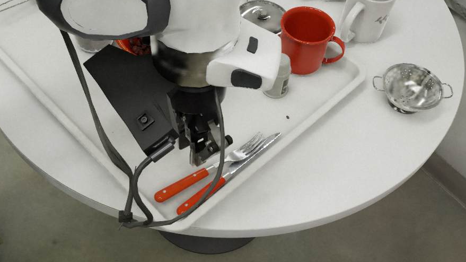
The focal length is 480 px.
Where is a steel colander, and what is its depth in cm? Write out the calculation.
Location: (401, 88)
Endpoints: (388, 101), (433, 73)
Size in pixels = √((433 - 388)² + (101 - 73)²) = 53 px
True size ≈ 8.6 cm
Depth = focal length × true size / size in pixels = 480 × 8.6 / 53 = 77.9 cm
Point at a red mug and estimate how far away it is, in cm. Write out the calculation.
Location: (312, 33)
Endpoints: (294, 8), (321, 65)
Size in pixels = √((321 - 294)² + (65 - 8)²) = 63 px
True size ≈ 10.8 cm
Depth = focal length × true size / size in pixels = 480 × 10.8 / 63 = 82.3 cm
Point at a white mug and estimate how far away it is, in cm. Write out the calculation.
Location: (372, 7)
Endpoints: (345, 2), (389, 16)
Size in pixels = √((389 - 345)² + (16 - 2)²) = 46 px
True size ≈ 8.0 cm
Depth = focal length × true size / size in pixels = 480 × 8.0 / 46 = 83.5 cm
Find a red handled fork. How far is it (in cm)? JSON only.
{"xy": [170, 189], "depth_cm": 67.8}
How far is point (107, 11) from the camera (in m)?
0.381
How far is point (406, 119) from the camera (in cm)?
79.6
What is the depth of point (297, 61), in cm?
80.3
